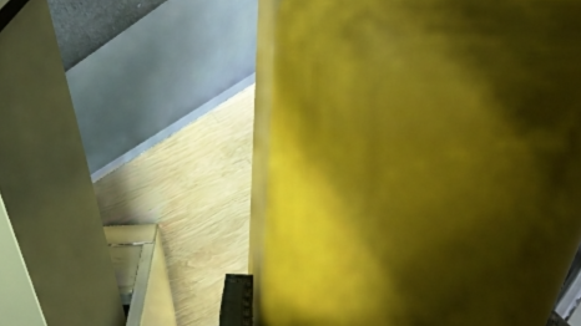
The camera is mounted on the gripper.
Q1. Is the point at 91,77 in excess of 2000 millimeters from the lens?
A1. No

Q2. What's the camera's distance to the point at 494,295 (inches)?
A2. 4.4 inches

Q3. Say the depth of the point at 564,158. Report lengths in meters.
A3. 0.098 meters

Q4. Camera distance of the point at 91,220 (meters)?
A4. 0.570 meters

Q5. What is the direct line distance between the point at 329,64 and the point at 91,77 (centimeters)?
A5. 126.4 centimeters

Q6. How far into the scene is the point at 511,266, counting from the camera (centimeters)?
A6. 10.8 centimeters

